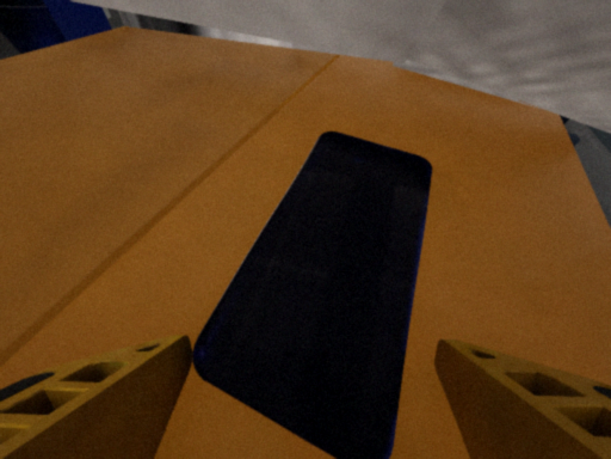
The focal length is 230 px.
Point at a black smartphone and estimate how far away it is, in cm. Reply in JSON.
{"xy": [333, 289], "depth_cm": 10.4}
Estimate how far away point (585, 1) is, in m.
0.12
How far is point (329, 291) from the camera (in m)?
0.10
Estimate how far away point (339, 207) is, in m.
0.13
